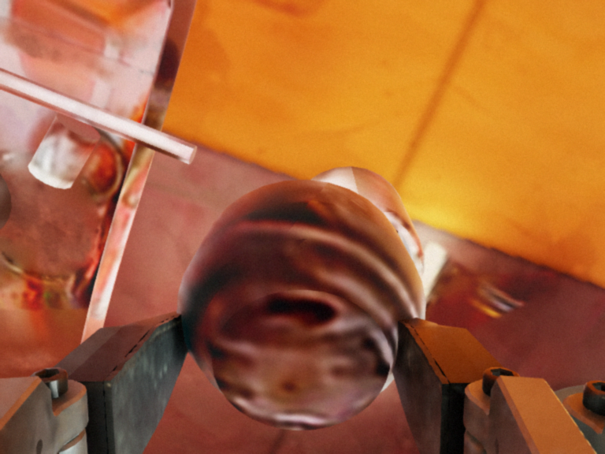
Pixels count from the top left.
(1) Tell which is farther away: point (124, 388) or point (74, 46).
Solution: point (74, 46)
(2) Relative to the camera, is point (61, 124) farther off than point (9, 257)?
Solution: nope
(3) Where along the depth axis is point (412, 401), counting from the camera, in cm? Leave out the unit.
Solution: 9.9
(4) Estimate the camera's range to point (432, 326). Use cm. Leave out the unit.
Solution: 10.4
(5) Guess how far point (308, 406) is from the lens. Use cm. Leave out the unit.
Solution: 11.2
